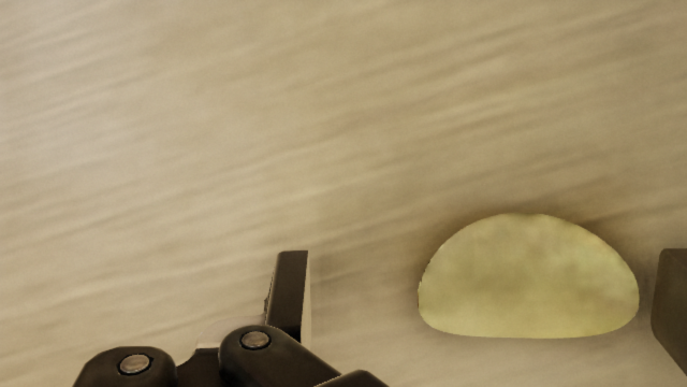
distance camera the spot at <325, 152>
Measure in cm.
approximately 16.8 centimeters
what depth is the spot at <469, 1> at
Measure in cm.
approximately 15.6 centimeters
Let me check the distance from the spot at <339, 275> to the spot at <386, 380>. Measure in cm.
approximately 3.3 centimeters
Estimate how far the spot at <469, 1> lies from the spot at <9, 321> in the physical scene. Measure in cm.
approximately 14.2 centimeters
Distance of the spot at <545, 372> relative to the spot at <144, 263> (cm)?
approximately 10.9 centimeters
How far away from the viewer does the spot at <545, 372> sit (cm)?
approximately 18.5 centimeters
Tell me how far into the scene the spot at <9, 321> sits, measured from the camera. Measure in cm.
approximately 18.3 centimeters
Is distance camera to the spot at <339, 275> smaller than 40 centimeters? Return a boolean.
true
